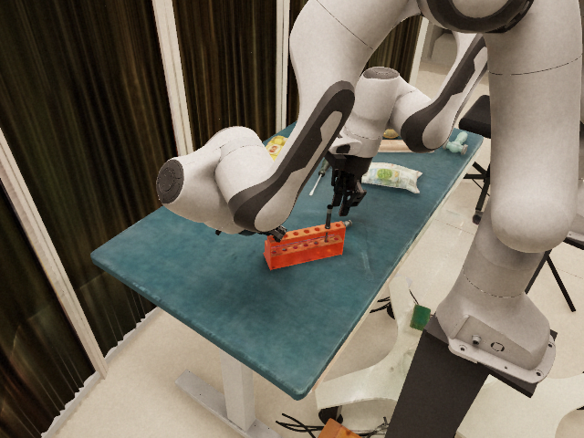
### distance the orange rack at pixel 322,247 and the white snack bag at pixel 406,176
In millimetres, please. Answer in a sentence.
As the crow flies, the orange rack at pixel 322,247 to the white snack bag at pixel 406,176 is 382 millimeters.

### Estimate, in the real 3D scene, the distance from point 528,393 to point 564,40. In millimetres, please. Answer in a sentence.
The distance of point 528,393 from point 564,40 is about 581 millimeters.

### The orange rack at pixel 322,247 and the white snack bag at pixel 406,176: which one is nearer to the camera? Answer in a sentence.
Of the orange rack at pixel 322,247 and the white snack bag at pixel 406,176, the camera is closer to the orange rack.

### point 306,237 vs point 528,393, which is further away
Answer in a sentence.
Out of point 306,237 and point 528,393, the one further from the camera is point 306,237.

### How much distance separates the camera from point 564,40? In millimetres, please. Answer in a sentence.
Point 564,40 lies at roughly 513 millimeters from the camera.

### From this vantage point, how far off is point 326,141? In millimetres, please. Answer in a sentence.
The depth of point 326,141 is 588 millimeters.

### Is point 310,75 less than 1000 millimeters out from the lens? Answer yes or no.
Yes

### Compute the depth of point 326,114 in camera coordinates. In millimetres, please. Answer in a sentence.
The scene depth at point 326,114 is 554 millimeters.

